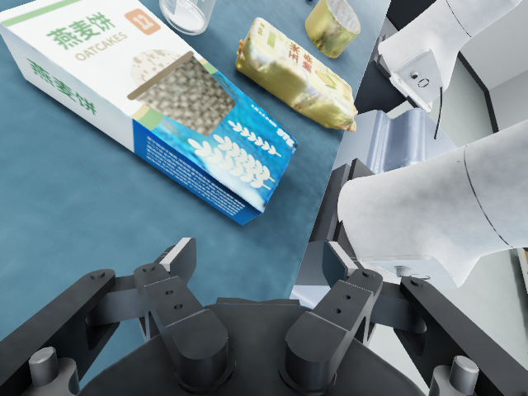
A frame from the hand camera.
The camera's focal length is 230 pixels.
| planar gripper move to the yellow snack pack at (279, 70) | 0.9 in to the right, 6.4 in up |
| left-right and up-down from the tool axis to the yellow tape roll at (339, 25) | 5.2 in to the right, 10.8 in up |
| closest to fingertips between point (395, 189) and point (97, 240) | point (97, 240) |
| fingertip move to point (270, 35) | 0.4 in to the right, 8.0 in up, 6.5 in forward |
| forward distance from the gripper tips along the approach axis to the yellow tape roll at (339, 25) | 11.4 in |
| gripper advance to level with the yellow snack pack at (279, 70) | 6.4 in |
